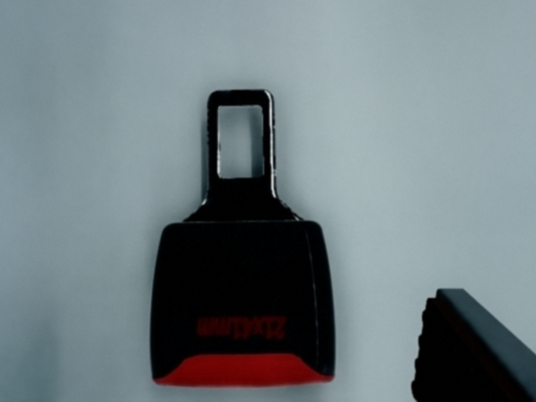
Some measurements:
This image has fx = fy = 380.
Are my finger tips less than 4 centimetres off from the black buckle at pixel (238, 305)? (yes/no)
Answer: yes
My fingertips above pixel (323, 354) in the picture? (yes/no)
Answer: yes
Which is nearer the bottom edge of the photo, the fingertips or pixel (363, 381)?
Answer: pixel (363, 381)
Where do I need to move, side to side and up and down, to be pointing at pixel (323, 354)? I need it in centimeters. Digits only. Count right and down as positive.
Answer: [+2.7, +2.1]
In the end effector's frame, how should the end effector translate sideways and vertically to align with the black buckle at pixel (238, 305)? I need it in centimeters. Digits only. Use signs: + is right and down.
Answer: [+0.5, +1.1]
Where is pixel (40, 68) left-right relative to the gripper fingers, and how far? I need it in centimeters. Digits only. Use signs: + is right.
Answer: -6.6
